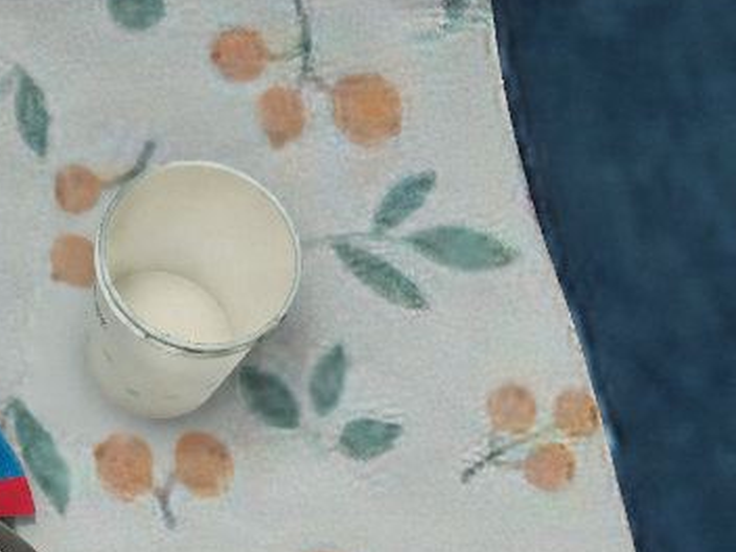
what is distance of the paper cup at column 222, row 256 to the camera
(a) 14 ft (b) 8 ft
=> b
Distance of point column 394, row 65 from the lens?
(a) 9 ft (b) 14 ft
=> a
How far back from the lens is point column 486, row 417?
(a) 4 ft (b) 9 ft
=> b
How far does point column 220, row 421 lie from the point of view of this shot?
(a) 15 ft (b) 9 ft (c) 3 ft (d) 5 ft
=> b
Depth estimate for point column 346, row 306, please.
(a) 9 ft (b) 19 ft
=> a
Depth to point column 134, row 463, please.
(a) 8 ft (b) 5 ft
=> a
